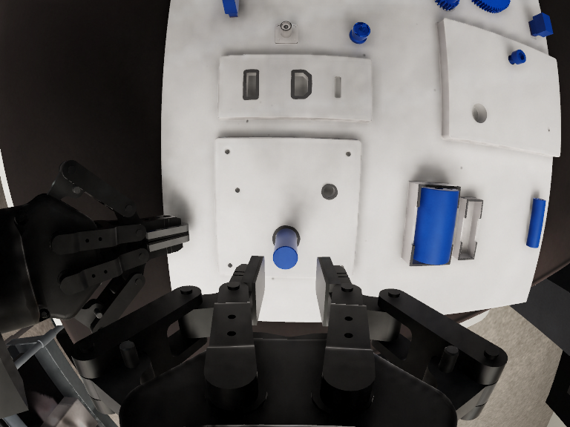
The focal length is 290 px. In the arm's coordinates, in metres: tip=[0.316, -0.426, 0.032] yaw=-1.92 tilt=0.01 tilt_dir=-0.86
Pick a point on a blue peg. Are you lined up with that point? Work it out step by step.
Blue peg: pixel (288, 251)
Going straight down, the gripper lands at: (290, 256)
Offset right in the picture ≈ -0.001 m
Offset up in the picture ≈ 0.004 m
Picture right, in the arm's axes = (cos(yaw), sin(yaw)) = (cos(-1.92), sin(-1.92)) = (-0.342, -0.940)
Picture up, in the arm's axes = (-sin(yaw), cos(yaw)) = (0.940, -0.342)
Move = offset right * picture right + offset up * picture up = -0.001 * (-0.342, -0.940) + 0.004 * (0.940, -0.342) = (0.004, 0.000) m
Target = tip + move = (0.316, -0.426) + (0.004, 0.000) = (0.320, -0.426) m
Distance to move = sqrt(0.004^2 + 0.000^2) = 0.004 m
Lined up (within 0.02 m)? 0.004 < 0.02, so yes
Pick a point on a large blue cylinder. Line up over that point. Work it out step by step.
Large blue cylinder: pixel (439, 200)
Going straight down, the gripper lands at: (290, 256)
Offset right in the picture ≈ 0.109 m
Offset up in the picture ≈ 0.037 m
Picture right, in the arm's axes = (cos(yaw), sin(yaw)) = (cos(-1.92), sin(-1.92)) = (-0.342, -0.940)
Picture up, in the arm's axes = (-sin(yaw), cos(yaw)) = (0.940, -0.342)
Move = offset right * picture right + offset up * picture up = 0.109 * (-0.342, -0.940) + 0.037 * (0.940, -0.342) = (-0.002, -0.115) m
Target = tip + move = (0.316, -0.426) + (-0.002, -0.115) = (0.314, -0.541) m
Distance to move = sqrt((-0.002)^2 + (-0.115)^2) = 0.115 m
Lined up to begin with (within 0.02 m)? 0.115 >= 0.02, so no
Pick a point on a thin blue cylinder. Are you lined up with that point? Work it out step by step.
Thin blue cylinder: pixel (534, 222)
Going straight down, the gripper lands at: (290, 256)
Offset right in the picture ≈ 0.244 m
Offset up in the picture ≈ 0.016 m
Picture right, in the arm's axes = (cos(yaw), sin(yaw)) = (cos(-1.92), sin(-1.92)) = (-0.342, -0.940)
Picture up, in the arm's axes = (-sin(yaw), cos(yaw)) = (0.940, -0.342)
Move = offset right * picture right + offset up * picture up = 0.244 * (-0.342, -0.940) + 0.016 * (0.940, -0.342) = (-0.068, -0.235) m
Target = tip + move = (0.316, -0.426) + (-0.068, -0.235) = (0.248, -0.661) m
Distance to move = sqrt((-0.068)^2 + (-0.235)^2) = 0.245 m
Lined up (within 0.02 m)? 0.245 >= 0.02, so no
